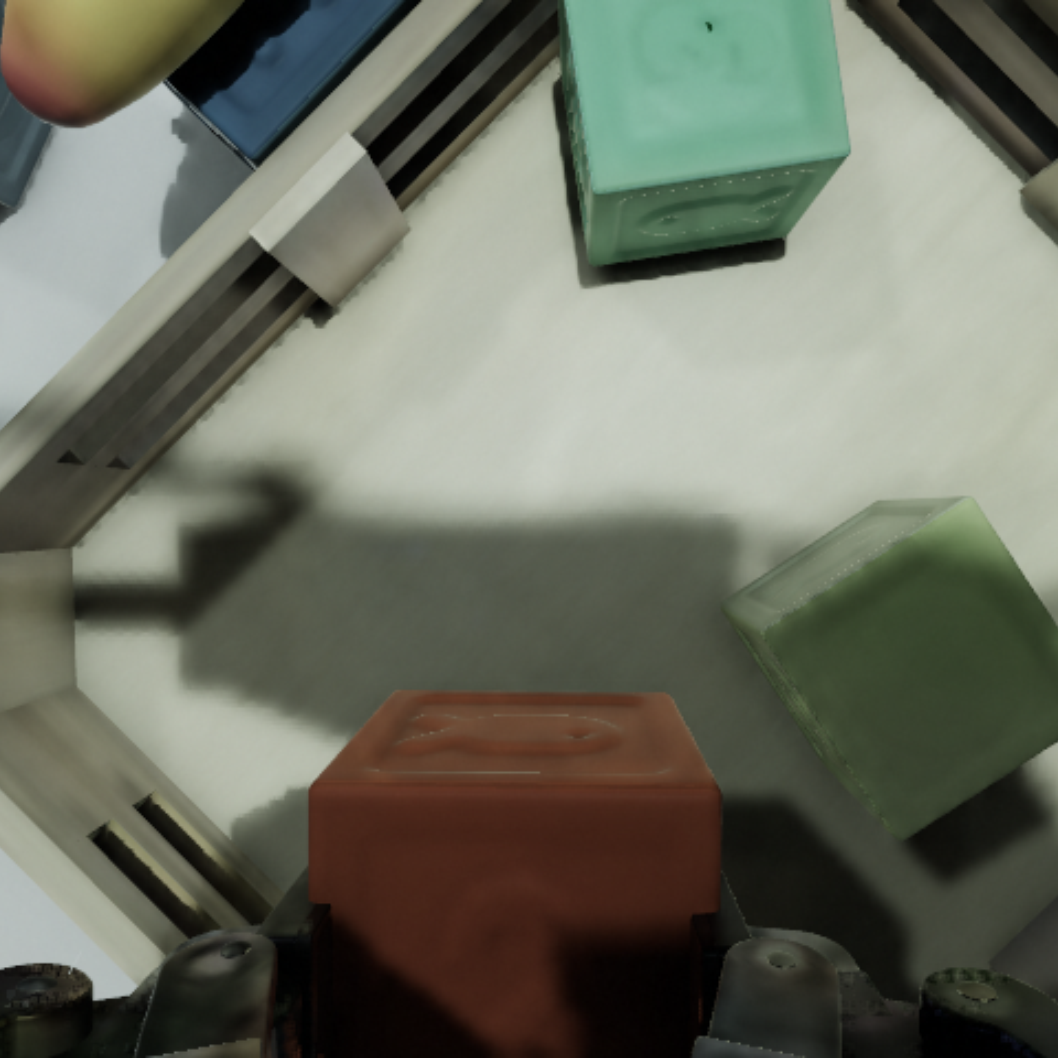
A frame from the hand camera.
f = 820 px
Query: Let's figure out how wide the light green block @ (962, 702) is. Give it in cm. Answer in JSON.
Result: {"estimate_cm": 6.4}
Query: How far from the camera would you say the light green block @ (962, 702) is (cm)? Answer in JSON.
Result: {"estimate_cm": 17.1}
